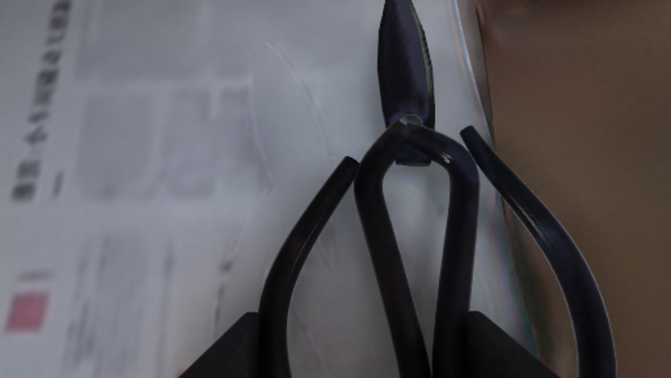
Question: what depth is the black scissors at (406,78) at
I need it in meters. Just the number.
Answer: 0.134

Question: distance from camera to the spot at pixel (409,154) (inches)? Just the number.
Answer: 4.8

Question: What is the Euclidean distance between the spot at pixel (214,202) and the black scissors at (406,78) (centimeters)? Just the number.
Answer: 8.9

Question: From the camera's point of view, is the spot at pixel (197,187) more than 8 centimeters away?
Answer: Yes.

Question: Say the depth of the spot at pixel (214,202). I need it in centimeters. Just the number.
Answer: 16.6

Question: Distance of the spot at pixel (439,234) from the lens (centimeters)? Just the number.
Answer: 15.8

